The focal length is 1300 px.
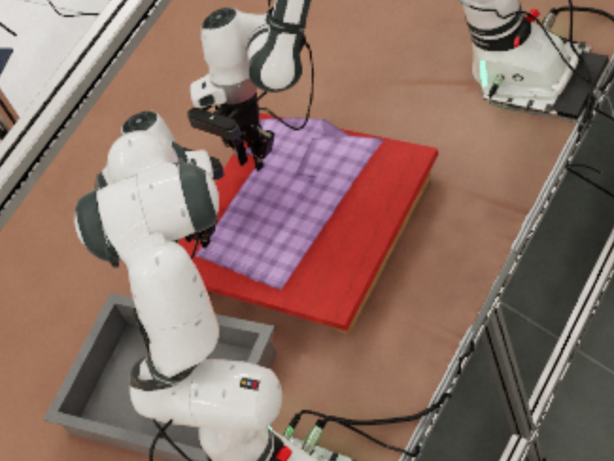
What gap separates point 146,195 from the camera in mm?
1908

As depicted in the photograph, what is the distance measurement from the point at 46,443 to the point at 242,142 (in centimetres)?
72.6

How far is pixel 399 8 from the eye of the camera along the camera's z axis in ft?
9.873

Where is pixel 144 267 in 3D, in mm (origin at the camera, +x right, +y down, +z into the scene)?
(-237, 54, 1887)

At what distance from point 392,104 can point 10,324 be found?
94.9cm

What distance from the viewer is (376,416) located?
2386mm

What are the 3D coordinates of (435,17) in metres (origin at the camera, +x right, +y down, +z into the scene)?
(0.292, -0.483, 2.959)

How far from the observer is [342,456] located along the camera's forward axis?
7.650ft

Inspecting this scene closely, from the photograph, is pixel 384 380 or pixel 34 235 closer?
pixel 384 380

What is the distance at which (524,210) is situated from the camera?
2568 mm

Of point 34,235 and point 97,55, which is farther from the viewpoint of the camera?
point 34,235

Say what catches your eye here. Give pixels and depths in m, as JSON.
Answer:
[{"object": "board", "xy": [344, 271], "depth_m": 2.507}]

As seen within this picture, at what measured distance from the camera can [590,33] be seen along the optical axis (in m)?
2.803

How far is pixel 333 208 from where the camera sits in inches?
102.28

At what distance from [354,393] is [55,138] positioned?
1194 millimetres

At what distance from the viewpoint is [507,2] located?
8.509 feet

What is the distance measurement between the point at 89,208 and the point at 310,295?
2.247ft

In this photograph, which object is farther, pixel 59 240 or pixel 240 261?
pixel 59 240
